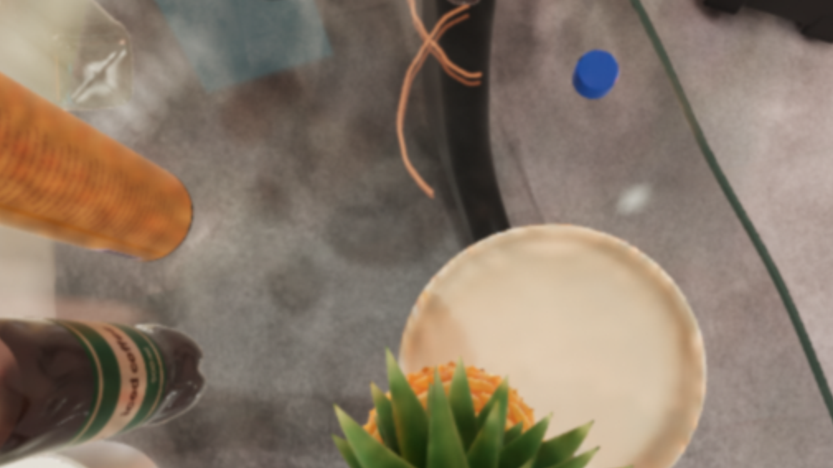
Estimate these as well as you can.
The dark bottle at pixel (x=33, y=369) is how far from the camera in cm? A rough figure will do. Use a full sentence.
The estimated depth of the dark bottle at pixel (x=33, y=369) from the camera is 21 cm.
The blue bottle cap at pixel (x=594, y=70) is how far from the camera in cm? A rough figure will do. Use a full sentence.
The estimated depth of the blue bottle cap at pixel (x=594, y=70) from the camera is 37 cm.
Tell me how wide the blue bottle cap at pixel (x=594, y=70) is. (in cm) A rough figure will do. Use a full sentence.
Width-wise, the blue bottle cap at pixel (x=594, y=70) comes in at 3 cm.
